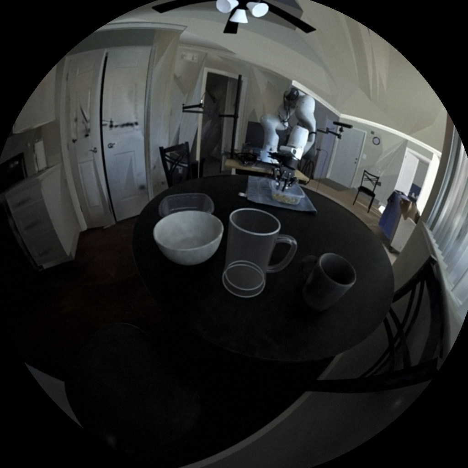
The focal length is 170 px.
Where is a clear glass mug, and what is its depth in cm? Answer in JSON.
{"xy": [246, 242], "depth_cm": 26.0}
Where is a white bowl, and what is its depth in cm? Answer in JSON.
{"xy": [189, 246], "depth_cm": 43.3}
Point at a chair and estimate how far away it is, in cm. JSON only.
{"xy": [166, 410], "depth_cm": 26.3}
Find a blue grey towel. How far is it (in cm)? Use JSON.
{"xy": [254, 194], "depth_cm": 78.5}
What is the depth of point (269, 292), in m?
0.348
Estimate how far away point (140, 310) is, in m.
0.954
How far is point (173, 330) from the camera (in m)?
0.892
